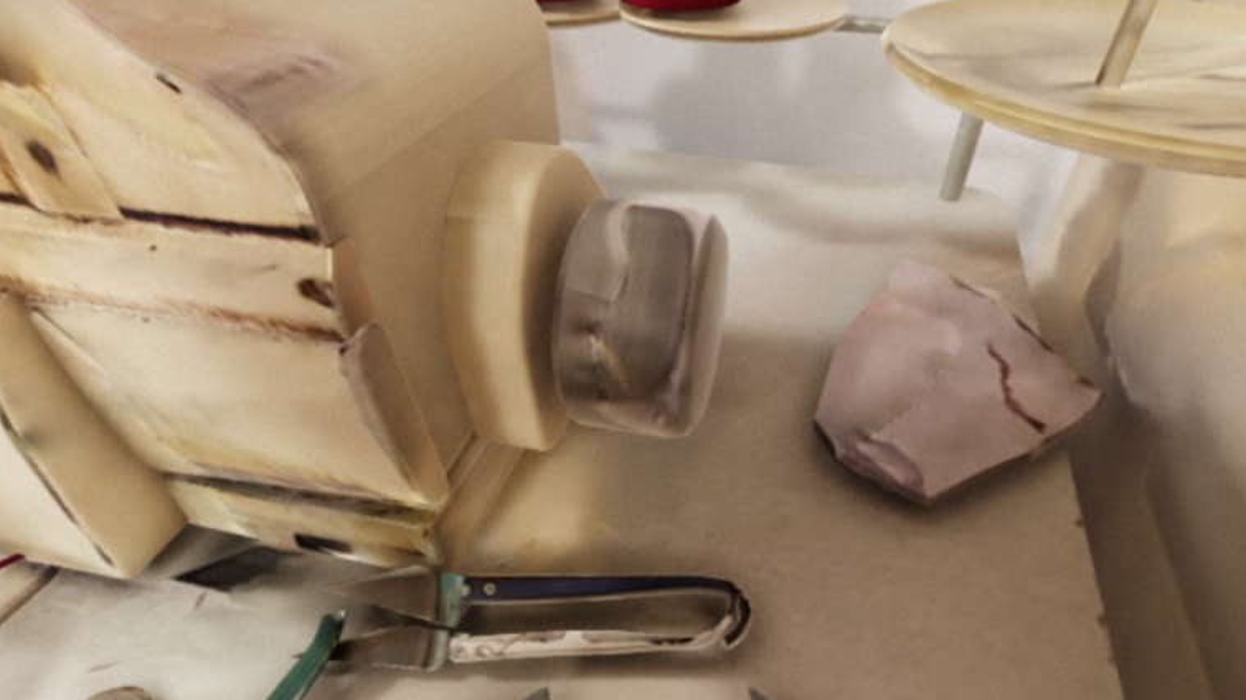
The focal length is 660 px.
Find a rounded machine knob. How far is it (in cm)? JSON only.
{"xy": [659, 329], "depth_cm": 15.8}
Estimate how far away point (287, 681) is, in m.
0.16
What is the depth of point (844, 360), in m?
0.24
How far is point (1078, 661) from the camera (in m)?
0.17
